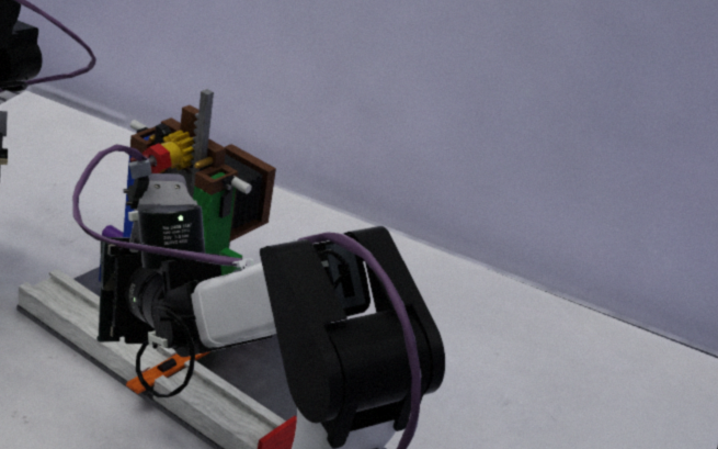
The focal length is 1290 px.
larger camera distance the point at (x=35, y=212) or the gear at pixel (x=182, y=149): the point at (x=35, y=212)
larger camera distance the point at (x=422, y=273) or the point at (x=292, y=339): the point at (x=422, y=273)
the point at (x=714, y=427) camera distance: 1.51 m
the point at (x=237, y=227) z distance from camera: 1.51 m
